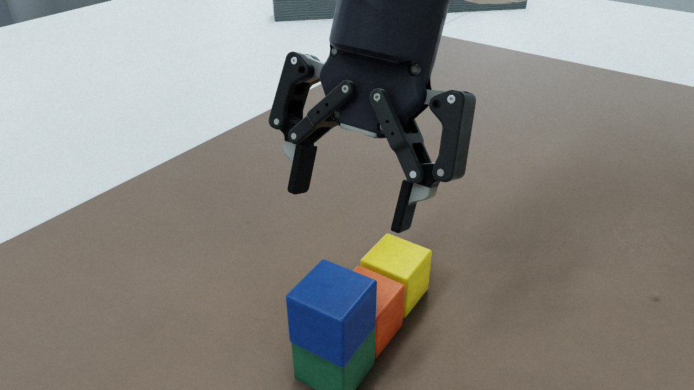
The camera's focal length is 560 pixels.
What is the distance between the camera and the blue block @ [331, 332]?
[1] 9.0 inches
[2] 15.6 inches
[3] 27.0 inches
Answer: [2] 15.6 inches
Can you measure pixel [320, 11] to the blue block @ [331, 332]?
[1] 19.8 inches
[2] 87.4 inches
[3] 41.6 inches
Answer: [3] 41.6 inches
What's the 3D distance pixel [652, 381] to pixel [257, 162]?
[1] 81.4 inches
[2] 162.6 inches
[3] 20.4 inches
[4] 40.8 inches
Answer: [3] 20.4 inches
